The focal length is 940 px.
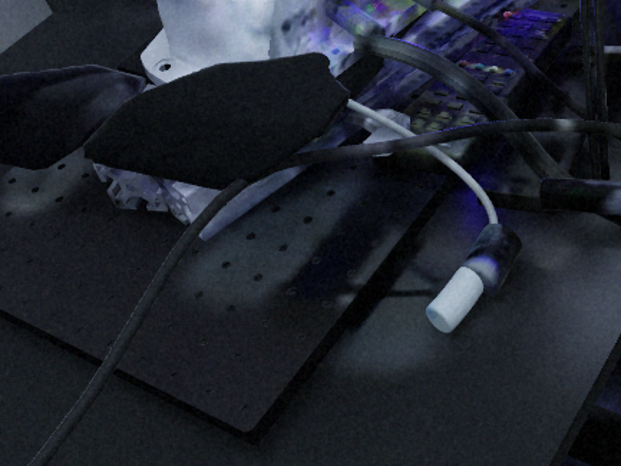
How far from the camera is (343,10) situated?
0.58m

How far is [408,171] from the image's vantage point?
1.936 feet

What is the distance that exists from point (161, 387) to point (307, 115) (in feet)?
0.55

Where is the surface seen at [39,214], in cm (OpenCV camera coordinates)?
(-18.2, -1.3, 65.1)

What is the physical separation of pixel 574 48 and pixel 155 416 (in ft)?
1.21

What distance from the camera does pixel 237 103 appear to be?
522 mm

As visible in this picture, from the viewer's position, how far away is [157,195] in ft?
1.98

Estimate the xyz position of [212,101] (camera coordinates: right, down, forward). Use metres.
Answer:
(-0.054, -0.073, 0.528)

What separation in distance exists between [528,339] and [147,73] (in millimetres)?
314

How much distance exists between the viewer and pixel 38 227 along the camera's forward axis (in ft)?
2.10

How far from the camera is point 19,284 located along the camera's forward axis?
1.986 ft

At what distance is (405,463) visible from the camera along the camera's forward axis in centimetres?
46.1

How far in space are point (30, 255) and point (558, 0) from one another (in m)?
0.41

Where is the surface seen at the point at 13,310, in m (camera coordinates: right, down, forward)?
(-0.180, 0.047, 0.590)

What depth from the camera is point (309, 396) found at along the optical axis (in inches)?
19.84

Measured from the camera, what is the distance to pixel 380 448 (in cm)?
47.1
